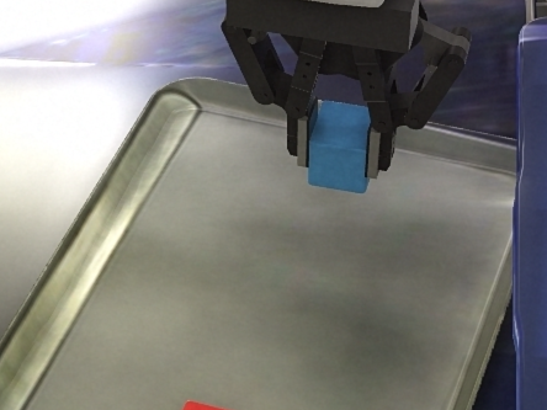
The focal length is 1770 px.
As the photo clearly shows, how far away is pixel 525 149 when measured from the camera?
90.4cm

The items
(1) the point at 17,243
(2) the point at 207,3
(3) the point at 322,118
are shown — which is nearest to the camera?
(3) the point at 322,118

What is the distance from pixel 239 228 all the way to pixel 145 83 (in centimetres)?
15.6

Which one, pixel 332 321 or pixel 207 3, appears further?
pixel 207 3

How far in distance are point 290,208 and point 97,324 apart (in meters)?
0.15

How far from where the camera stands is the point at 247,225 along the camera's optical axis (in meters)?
1.08

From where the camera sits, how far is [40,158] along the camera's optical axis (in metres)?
1.12

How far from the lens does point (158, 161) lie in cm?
111.8

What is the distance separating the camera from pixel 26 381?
0.98 m

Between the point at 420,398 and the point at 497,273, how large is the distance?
109 millimetres

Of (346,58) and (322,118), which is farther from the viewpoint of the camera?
(322,118)

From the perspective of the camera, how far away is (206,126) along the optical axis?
1144 millimetres

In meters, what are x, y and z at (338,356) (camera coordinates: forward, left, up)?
(1.000, -0.037, -0.086)

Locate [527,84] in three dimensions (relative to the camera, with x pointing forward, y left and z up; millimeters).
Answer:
(942, -136, 64)

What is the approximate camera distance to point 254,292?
1.04 m

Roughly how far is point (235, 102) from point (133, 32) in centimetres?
11.4

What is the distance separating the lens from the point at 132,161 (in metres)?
1.11
